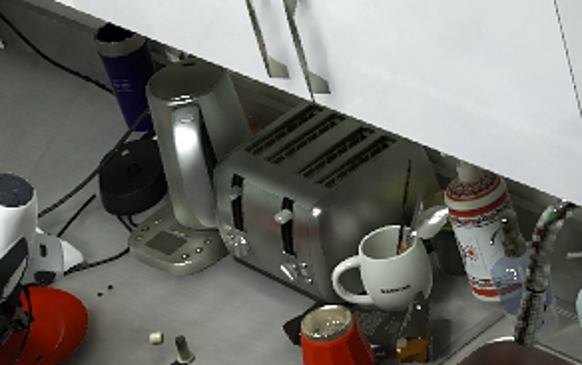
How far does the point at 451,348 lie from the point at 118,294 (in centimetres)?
58.4

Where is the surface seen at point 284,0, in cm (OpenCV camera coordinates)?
(-0.9, -22.6, 404.0)

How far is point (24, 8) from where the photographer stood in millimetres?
5428

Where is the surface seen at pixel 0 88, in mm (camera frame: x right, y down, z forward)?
(-486, -157, 5422)

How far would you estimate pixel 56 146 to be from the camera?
5218mm

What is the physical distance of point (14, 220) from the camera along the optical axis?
4.37m

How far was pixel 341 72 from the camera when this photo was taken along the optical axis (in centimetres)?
408.2

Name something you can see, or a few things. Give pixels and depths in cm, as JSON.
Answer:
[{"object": "white mug", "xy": [391, 292], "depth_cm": 453.0}]

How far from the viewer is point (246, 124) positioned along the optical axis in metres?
4.83

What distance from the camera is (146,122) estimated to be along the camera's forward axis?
5.18 m

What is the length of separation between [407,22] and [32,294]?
1.13 m

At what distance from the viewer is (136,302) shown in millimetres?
4784

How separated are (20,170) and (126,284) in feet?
1.42

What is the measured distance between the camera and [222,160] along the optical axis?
4.72m
